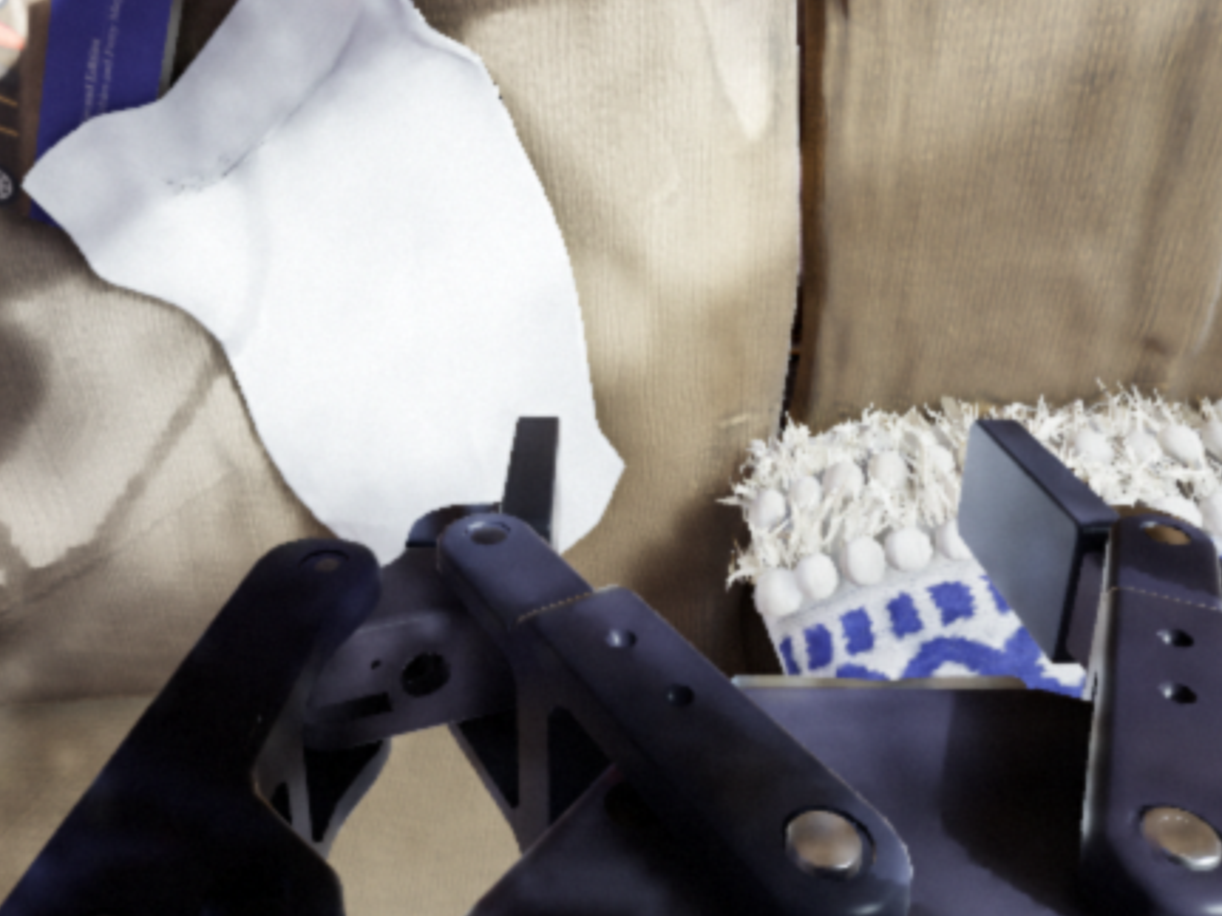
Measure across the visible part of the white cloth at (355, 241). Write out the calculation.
Actual span ~ 29.0 cm
Edges: (193, 60), (600, 514)
Apparent span = sqrt((600 - 193)**2 + (514 - 60)**2) = 610 px
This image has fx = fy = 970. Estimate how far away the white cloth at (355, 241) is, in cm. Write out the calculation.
Distance from the camera = focal length * actual span / apparent span = 970 * 29.0 / 610 = 46.1 cm
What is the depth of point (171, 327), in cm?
50.9
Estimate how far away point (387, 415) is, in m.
0.495
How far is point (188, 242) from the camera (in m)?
0.471
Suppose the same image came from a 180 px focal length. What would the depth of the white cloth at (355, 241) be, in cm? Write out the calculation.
Distance from the camera = focal length * actual span / apparent span = 180 * 29.0 / 610 = 8.6 cm
